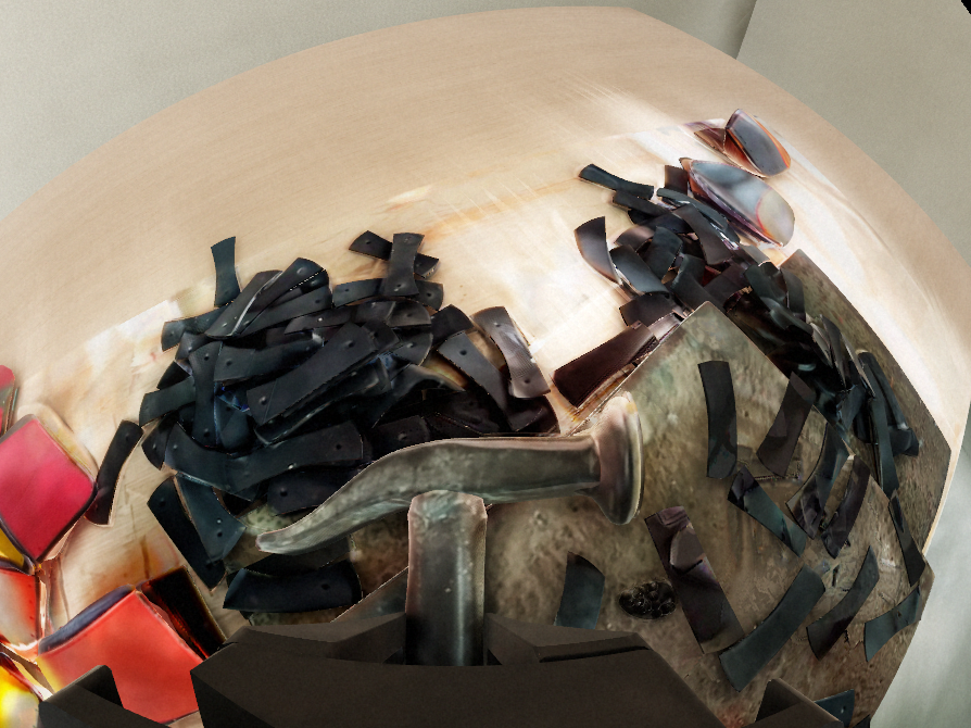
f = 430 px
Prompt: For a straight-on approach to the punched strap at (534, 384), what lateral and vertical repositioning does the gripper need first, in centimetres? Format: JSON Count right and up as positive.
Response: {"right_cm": 4.1, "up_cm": 8.6}

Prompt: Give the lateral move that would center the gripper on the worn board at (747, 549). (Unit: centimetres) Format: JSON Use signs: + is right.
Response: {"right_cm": 12.3}

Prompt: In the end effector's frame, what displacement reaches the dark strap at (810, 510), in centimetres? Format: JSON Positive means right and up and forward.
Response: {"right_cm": 16.4, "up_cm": 2.3, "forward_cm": 1.8}

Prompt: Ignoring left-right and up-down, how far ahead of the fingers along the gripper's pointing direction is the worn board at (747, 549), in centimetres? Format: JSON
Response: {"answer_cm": 1.6}

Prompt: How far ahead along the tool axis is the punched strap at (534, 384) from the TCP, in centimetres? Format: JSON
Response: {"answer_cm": 7.4}

